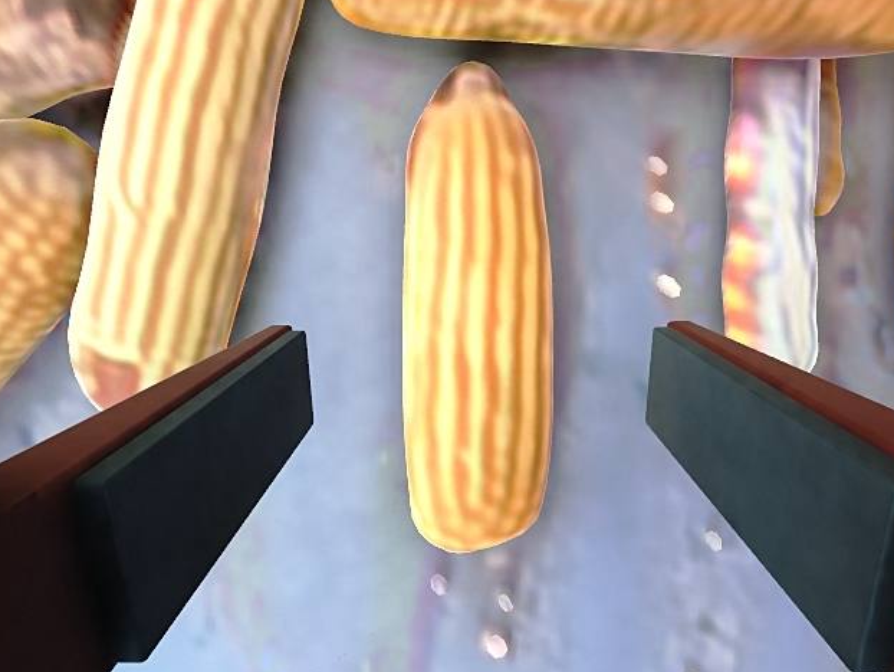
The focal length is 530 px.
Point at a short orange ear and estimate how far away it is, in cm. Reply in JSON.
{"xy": [486, 207], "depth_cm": 15.1}
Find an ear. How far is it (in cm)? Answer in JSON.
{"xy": [143, 264], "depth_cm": 15.1}
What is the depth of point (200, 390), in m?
0.068
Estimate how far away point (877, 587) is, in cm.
4.5
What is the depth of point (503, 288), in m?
0.149
